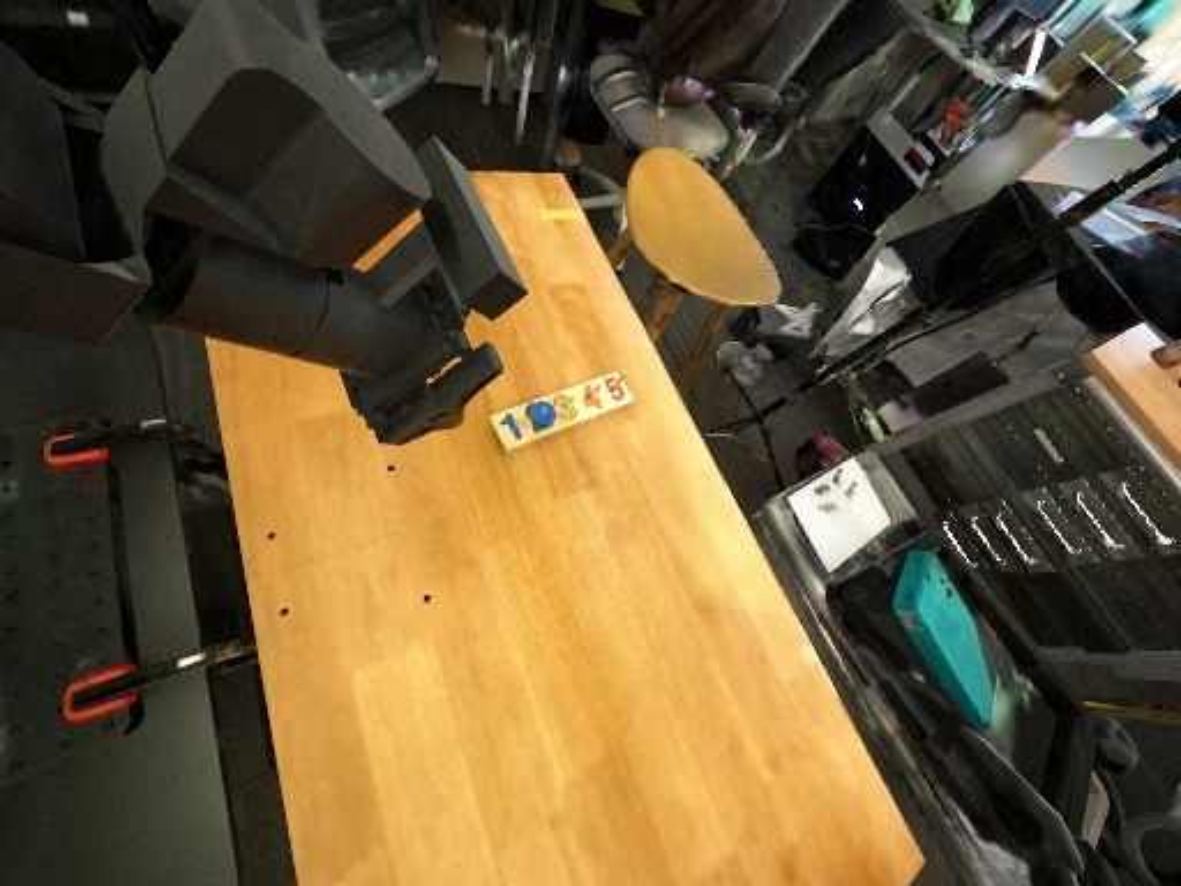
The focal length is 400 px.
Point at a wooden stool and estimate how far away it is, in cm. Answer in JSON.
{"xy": [663, 201], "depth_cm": 81.5}
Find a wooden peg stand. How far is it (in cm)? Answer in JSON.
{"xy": [598, 402], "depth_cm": 60.0}
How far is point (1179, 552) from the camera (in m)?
0.859
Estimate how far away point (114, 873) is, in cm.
30.5
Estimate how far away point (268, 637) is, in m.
0.388
